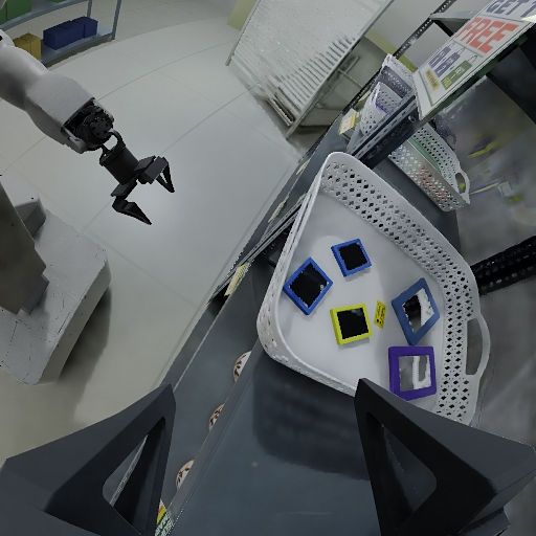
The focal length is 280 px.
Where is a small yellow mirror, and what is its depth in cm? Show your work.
Position in the image: (343, 320)
Opposite edges: (347, 305), (355, 340)
Apparent size = sqrt((355 - 347)^2 + (340 - 305)^2) = 36 px
Physical size: about 4.0 cm
Distance = focal length * physical size / apparent size = 280 * 4.0 / 36 = 31.1 cm
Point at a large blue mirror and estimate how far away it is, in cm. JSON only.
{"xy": [414, 318], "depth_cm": 35.4}
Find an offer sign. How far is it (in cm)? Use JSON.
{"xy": [433, 86], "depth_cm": 24.1}
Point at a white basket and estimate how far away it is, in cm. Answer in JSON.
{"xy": [331, 222], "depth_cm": 35.1}
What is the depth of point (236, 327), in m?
0.652
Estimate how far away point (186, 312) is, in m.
1.065
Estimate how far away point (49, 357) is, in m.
0.583
